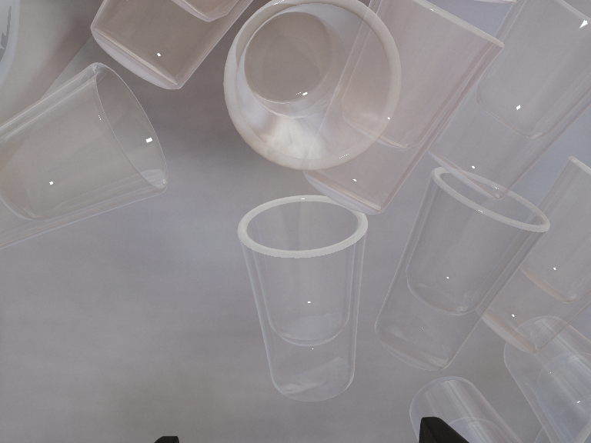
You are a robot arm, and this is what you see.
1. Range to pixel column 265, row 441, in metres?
0.216 metres
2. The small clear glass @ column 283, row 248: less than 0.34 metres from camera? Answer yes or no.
yes
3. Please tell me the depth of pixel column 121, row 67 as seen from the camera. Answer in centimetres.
16.7 centimetres
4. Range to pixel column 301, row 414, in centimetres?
21.4 centimetres
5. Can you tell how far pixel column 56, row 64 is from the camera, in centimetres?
16.6 centimetres
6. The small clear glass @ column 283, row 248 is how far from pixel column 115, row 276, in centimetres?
4.9 centimetres
